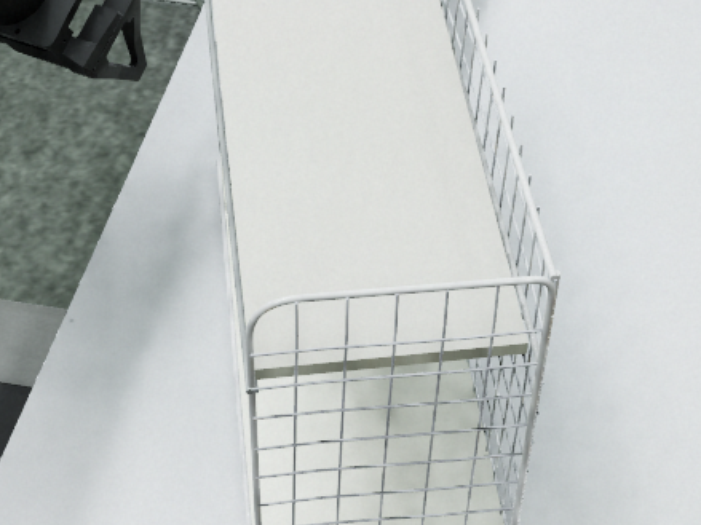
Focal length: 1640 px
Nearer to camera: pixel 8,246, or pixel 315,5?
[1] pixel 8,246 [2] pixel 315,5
[2] pixel 315,5
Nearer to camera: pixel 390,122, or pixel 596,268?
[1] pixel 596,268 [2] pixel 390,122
[2] pixel 390,122
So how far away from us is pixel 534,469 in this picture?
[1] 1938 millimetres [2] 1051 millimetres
[2] 1051 millimetres
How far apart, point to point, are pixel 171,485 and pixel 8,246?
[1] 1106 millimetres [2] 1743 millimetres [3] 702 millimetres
[1] 1106 millimetres
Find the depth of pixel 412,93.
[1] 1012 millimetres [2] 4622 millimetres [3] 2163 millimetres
[1] 1012 millimetres
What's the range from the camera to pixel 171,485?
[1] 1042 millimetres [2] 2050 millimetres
[1] 1042 millimetres
